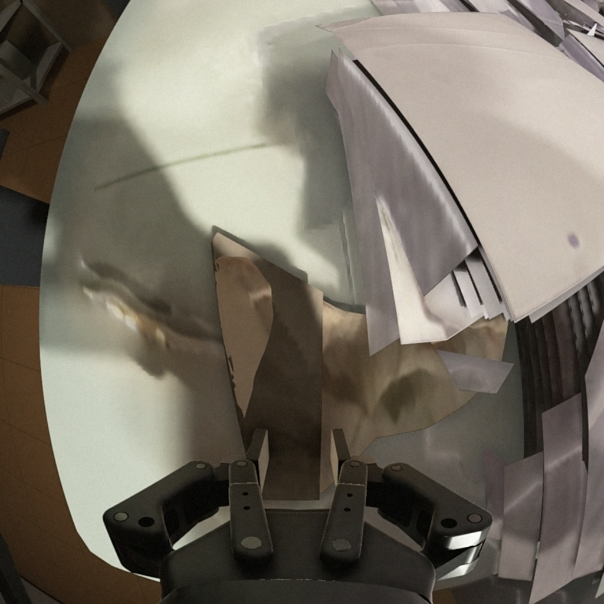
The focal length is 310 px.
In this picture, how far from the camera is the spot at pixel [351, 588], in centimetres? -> About 3.8 centimeters.
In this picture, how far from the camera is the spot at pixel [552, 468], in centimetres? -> About 12.1 centimeters.
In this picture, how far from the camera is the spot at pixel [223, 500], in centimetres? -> About 11.5 centimeters.
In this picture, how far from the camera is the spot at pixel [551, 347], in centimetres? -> About 14.3 centimeters.
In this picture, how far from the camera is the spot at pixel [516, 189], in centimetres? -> About 7.4 centimeters.
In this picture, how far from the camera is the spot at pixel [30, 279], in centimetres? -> About 32.7 centimeters.
